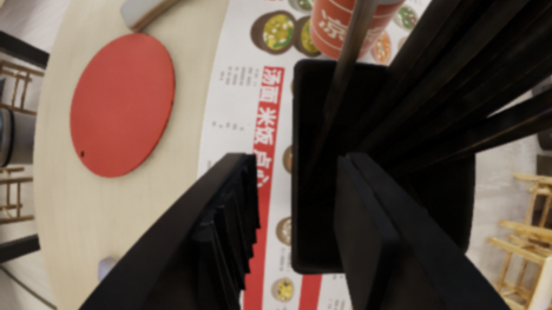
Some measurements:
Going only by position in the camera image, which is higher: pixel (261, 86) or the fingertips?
pixel (261, 86)
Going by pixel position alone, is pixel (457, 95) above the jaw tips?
yes
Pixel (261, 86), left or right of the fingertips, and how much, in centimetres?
3.5 left
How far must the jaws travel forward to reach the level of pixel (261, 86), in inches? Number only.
6.2
